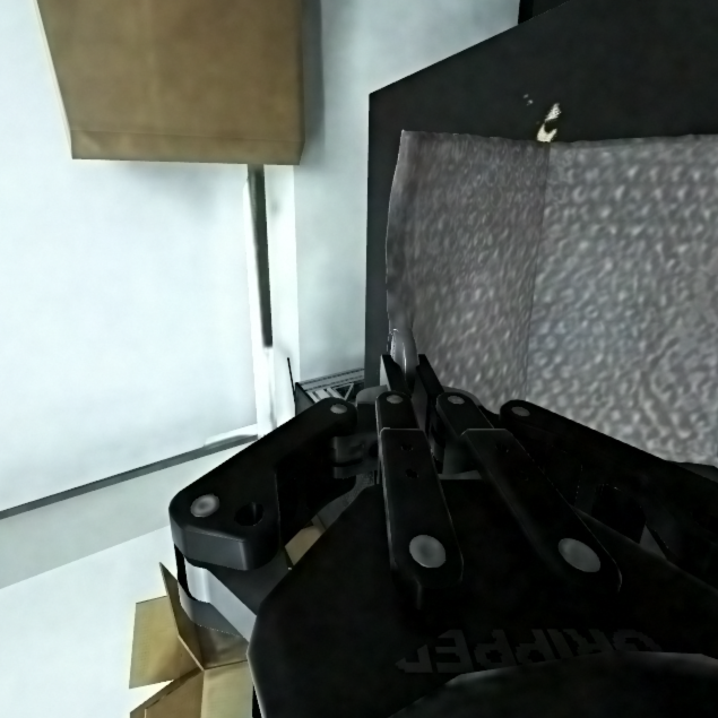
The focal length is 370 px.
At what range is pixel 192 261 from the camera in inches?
34.05

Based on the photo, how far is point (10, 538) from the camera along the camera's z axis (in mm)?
834

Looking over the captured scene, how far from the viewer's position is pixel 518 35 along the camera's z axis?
300 millimetres

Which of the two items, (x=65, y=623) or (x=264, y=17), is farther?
(x=65, y=623)

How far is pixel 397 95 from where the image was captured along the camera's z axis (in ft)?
1.436

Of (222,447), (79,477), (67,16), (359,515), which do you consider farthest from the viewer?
(222,447)

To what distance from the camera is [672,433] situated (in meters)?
0.284

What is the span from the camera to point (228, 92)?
576mm

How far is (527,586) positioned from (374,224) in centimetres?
53.6

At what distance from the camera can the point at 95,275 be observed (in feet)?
2.508

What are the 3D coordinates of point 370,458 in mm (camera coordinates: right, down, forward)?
(2, 27, 125)

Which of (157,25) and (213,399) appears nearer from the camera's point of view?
(157,25)

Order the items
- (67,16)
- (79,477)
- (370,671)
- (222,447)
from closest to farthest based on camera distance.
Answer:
(370,671) < (67,16) < (79,477) < (222,447)

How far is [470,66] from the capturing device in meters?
0.345

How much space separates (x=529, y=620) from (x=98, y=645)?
1.171m

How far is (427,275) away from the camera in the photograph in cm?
17.1

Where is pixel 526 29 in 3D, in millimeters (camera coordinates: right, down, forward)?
(149, -303, 294)

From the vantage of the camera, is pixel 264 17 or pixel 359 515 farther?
pixel 264 17

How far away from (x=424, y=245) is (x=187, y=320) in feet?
2.933

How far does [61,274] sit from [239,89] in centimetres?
54.4

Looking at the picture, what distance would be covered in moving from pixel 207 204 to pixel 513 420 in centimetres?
92.7

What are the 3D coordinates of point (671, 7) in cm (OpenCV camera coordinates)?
(20.7, -24.0, 22.3)

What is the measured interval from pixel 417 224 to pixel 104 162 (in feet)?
2.852
